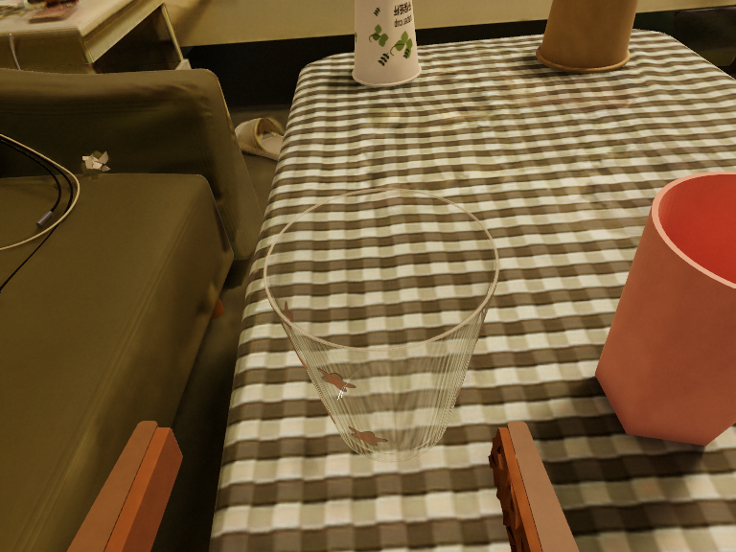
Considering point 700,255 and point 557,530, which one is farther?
point 700,255

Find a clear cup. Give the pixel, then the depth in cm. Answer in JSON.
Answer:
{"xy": [399, 259], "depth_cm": 19.5}

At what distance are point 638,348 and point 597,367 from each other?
4.7cm

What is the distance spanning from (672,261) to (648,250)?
0.043ft

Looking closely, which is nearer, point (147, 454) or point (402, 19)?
point (147, 454)

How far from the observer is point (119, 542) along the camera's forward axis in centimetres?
8.5

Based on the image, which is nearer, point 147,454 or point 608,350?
point 147,454

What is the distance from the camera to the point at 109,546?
0.084 m

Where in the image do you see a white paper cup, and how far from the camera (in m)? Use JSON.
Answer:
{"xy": [379, 59], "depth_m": 0.455}

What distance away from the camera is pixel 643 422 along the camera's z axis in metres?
0.190

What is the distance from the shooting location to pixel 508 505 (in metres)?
0.095

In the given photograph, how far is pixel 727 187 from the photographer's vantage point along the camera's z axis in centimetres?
16.8

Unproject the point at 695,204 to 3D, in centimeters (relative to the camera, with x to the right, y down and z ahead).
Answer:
(12.1, -2.6, 17.3)

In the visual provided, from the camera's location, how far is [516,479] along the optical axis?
0.311 feet

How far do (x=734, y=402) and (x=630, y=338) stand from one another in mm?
38

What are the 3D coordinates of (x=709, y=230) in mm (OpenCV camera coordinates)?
(131, -17, 179)

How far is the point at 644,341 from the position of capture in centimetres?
17.0

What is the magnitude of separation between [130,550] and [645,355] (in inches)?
6.68

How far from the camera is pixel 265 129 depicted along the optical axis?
1.336m
